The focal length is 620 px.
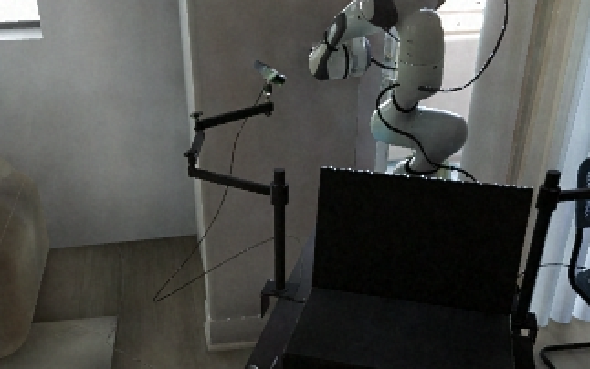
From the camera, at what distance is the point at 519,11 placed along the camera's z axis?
83.98 inches

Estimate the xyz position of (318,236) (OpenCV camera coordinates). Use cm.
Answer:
(5.0, 11.5, 133.5)

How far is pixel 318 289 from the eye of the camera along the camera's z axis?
135.4 centimetres

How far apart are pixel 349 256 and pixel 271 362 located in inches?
11.58

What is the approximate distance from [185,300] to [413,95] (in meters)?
1.782

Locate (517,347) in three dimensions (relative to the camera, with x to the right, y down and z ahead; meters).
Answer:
(0.455, 0.335, 1.241)

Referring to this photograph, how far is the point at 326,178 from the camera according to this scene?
1.309m

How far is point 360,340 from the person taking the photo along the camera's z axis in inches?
46.66

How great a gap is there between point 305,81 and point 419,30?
0.799 meters

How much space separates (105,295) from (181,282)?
0.380 meters

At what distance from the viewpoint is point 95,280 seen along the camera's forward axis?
3094 mm

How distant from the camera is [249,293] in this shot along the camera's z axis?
8.225ft

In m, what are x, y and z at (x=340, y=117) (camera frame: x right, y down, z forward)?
(0.165, -0.238, 2.314)

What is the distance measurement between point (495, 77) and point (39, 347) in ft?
6.970

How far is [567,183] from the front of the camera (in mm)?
2493

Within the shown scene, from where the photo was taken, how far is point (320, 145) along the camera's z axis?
233.5cm

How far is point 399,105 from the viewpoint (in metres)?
1.588
